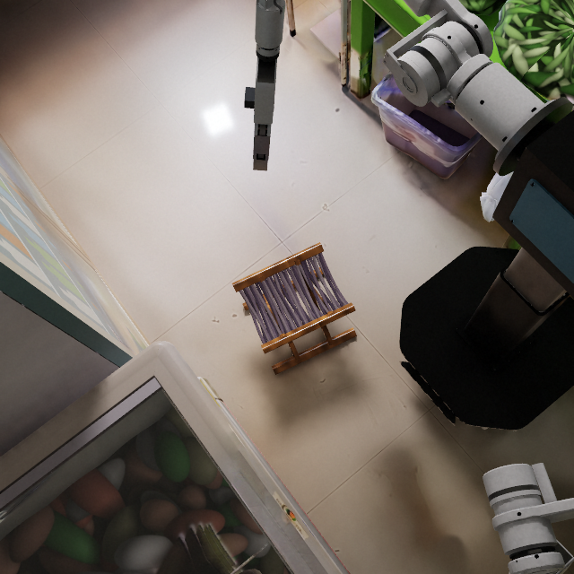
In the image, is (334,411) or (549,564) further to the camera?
(334,411)

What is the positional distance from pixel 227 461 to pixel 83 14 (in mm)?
2288

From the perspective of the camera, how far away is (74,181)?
2651 millimetres

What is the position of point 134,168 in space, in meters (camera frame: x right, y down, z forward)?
(-0.601, -0.470, 2.647)

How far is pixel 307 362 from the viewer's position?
233.8 cm

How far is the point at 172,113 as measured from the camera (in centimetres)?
271.4

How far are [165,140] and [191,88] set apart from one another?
0.26m

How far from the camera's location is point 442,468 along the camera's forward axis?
2.19 metres

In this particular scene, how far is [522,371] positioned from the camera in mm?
2016

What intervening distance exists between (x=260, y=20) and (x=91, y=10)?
199.6 centimetres

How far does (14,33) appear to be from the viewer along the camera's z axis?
291.5cm

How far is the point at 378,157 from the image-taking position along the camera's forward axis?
8.432 ft

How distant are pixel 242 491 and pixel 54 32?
2.33m

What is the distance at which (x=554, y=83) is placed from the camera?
1.73m

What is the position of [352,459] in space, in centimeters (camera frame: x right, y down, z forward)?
(21.6, 57.3, 222.0)

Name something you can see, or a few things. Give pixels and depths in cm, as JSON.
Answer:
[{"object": "wooden stool", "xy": [275, 299], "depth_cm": 215.3}]

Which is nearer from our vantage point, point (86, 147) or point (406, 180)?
point (406, 180)

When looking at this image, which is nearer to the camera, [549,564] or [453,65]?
[549,564]
